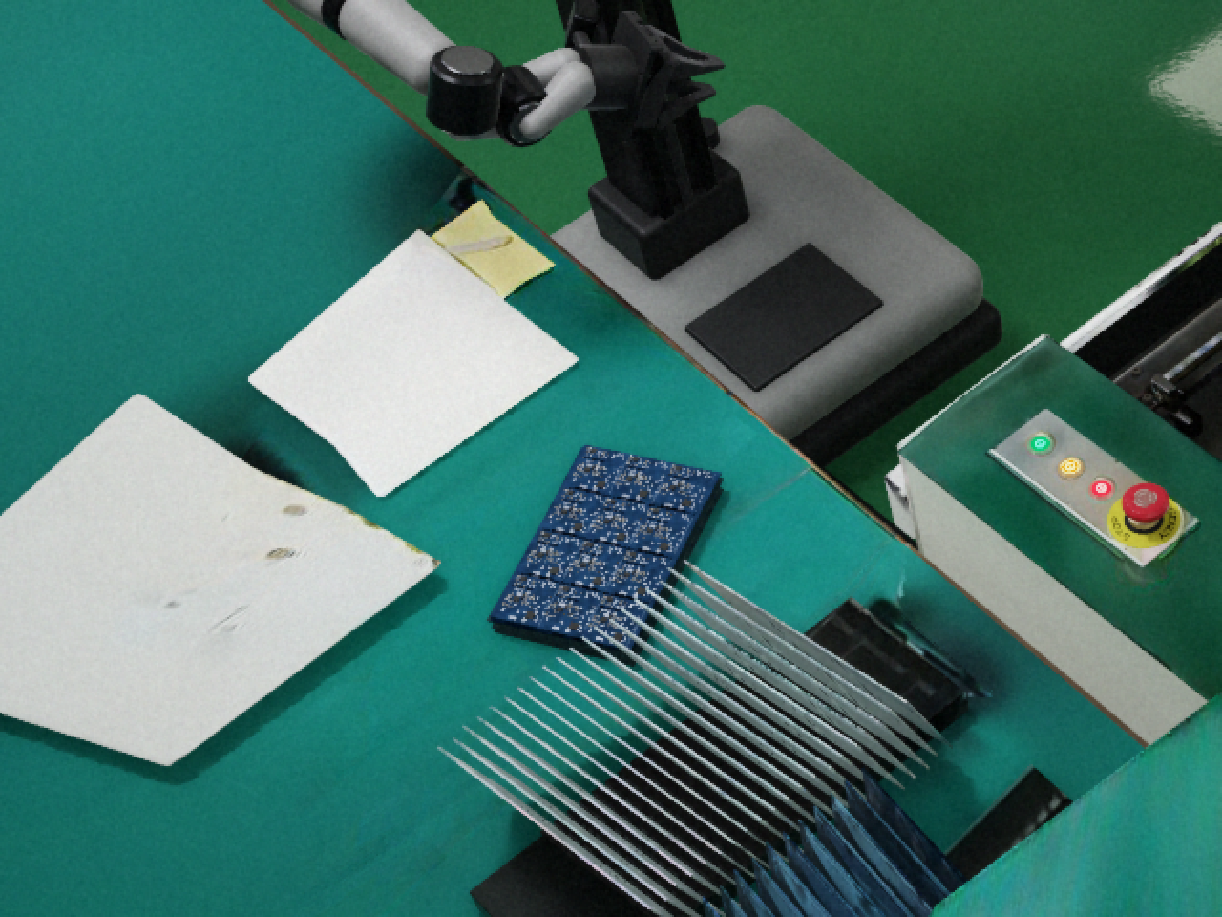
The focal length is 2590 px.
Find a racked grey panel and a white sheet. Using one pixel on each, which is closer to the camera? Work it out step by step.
Racked grey panel: pixel (863, 759), depth ≈ 199.0 cm
White sheet: pixel (176, 579), depth ≈ 231.9 cm
Depths: 199.0 < 231.9
Answer: racked grey panel
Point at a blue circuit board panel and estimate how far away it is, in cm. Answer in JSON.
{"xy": [568, 618], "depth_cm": 219.7}
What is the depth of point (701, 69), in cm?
233.5
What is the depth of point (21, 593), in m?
2.349
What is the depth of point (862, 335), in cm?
312.2
